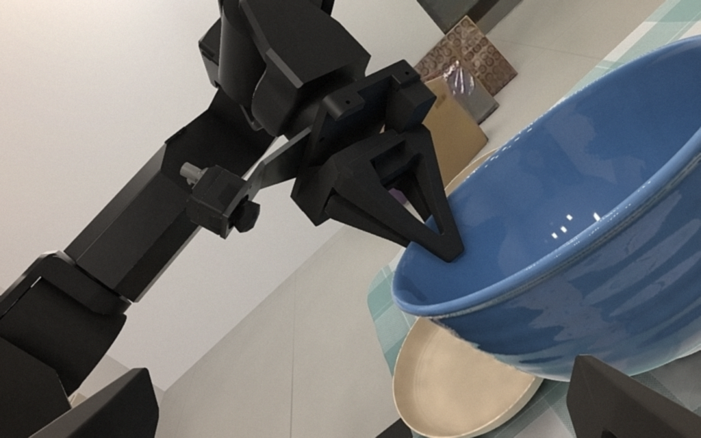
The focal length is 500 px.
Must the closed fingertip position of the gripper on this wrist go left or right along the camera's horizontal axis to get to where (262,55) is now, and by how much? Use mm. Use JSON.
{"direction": "left", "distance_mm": 52}

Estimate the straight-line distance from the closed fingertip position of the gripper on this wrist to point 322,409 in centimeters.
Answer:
150.1

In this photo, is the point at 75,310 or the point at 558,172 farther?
the point at 75,310

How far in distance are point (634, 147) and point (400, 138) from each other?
12.4 cm

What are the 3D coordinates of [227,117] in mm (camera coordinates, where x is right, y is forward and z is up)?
(-146, 600, 121)

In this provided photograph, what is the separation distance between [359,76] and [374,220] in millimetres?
91

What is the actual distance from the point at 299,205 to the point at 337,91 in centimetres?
9.4

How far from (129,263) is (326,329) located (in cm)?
139.0

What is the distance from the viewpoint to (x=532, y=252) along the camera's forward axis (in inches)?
11.64

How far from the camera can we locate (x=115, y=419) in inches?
3.57

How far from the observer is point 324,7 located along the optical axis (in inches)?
13.55

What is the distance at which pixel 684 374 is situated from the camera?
0.372 meters

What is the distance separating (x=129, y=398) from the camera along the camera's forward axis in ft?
0.316

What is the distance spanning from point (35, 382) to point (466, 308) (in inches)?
15.68

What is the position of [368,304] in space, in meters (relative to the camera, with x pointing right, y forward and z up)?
(0.028, 0.786, -0.134)

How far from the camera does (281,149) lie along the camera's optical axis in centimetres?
27.3

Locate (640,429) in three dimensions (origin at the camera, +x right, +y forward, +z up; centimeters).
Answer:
(4.8, 8.3, -3.5)

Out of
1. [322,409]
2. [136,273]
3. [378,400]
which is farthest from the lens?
[322,409]

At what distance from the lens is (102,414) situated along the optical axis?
8.6 cm

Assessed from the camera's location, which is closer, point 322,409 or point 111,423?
point 111,423

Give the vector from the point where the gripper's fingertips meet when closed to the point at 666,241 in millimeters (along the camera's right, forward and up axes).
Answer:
(92, 42, 29)

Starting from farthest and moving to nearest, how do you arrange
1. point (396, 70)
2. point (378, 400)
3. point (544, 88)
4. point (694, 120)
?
point (544, 88), point (378, 400), point (396, 70), point (694, 120)

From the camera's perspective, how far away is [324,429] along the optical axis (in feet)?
4.712

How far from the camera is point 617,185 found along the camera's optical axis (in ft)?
0.914

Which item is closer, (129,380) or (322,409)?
(129,380)

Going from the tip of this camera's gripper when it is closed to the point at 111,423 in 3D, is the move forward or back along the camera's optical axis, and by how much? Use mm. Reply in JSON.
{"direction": "back", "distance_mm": 19}

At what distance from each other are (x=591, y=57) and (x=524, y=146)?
171.1 cm
